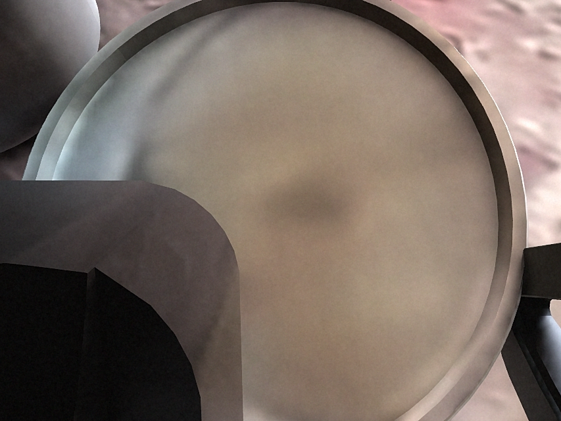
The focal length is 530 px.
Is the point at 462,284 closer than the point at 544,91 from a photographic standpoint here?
Yes

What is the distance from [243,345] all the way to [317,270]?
1.9 cm

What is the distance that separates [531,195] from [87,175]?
11.7 cm

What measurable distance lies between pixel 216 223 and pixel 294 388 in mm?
69

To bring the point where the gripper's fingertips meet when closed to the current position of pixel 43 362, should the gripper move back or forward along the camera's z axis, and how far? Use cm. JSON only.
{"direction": "back", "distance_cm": 7.7}

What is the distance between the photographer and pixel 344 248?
99 millimetres

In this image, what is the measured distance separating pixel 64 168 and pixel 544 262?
0.090 meters

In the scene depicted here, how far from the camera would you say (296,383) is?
92 mm

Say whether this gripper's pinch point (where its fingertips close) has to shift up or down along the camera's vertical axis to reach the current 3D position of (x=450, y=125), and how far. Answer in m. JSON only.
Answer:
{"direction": "up", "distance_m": 0.032}

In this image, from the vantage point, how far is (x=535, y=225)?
0.146 m

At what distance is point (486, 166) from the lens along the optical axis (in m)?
0.103

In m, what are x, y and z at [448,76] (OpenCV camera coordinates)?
(0.034, -0.027, 0.108)

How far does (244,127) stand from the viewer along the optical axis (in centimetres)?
10.7

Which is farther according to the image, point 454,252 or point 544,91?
point 544,91

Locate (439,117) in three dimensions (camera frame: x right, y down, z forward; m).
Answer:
(0.032, -0.019, 0.106)

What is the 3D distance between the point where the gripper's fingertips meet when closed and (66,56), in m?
0.092

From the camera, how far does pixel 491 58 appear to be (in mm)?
160

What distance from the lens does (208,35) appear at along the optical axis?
113 mm

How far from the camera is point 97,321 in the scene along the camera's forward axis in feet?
0.058

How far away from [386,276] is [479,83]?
1.69 inches

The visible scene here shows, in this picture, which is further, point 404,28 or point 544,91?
point 544,91

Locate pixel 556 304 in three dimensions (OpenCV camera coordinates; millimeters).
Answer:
(74, 25, 141)

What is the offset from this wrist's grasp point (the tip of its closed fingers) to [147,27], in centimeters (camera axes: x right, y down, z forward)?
(-2.6, -5.3, 0.1)

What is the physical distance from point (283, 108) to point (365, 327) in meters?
0.046

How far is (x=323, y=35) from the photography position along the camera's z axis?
0.368ft
